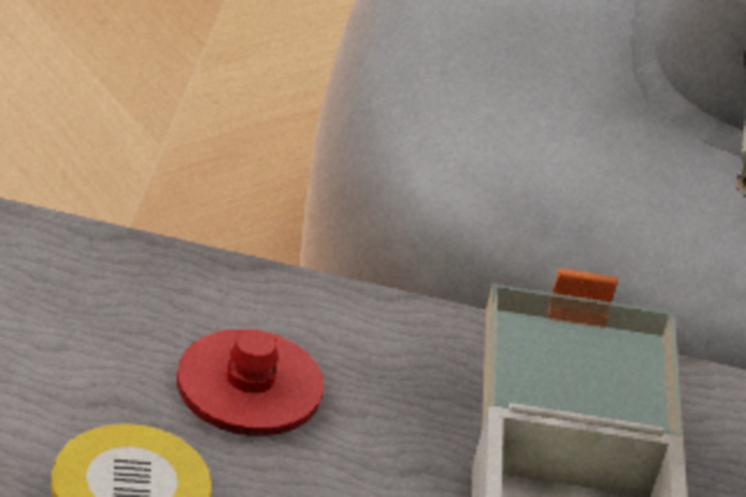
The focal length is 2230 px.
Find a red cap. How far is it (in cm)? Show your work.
Pixel: (217, 382)
Edges: (176, 383), (323, 383)
Size in pixels = 323 - 176 = 147 px
True size ≈ 6.0 cm
Distance from the camera = focal length × true size / size in pixels = 2230 × 6.0 / 147 = 91.0 cm
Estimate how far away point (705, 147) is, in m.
1.072
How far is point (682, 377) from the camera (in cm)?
94.2
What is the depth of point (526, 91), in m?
1.102
